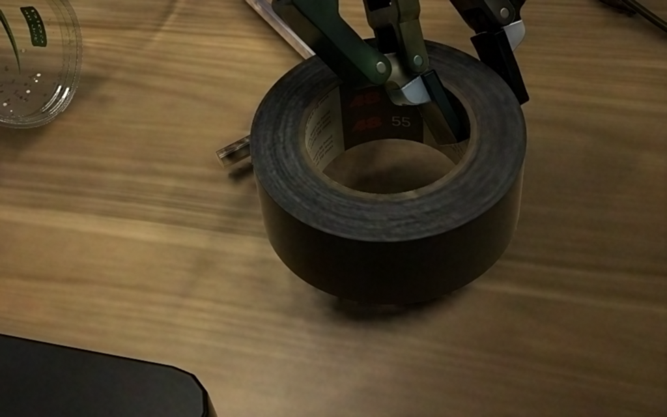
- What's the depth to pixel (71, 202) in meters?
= 0.615
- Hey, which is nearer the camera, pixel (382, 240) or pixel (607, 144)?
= pixel (382, 240)
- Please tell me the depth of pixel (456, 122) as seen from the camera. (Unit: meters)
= 0.500
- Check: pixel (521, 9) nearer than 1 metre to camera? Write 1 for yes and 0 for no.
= 1
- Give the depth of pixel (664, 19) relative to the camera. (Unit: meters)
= 0.635
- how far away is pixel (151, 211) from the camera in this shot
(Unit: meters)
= 0.597
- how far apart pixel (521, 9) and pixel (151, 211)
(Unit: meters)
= 0.260
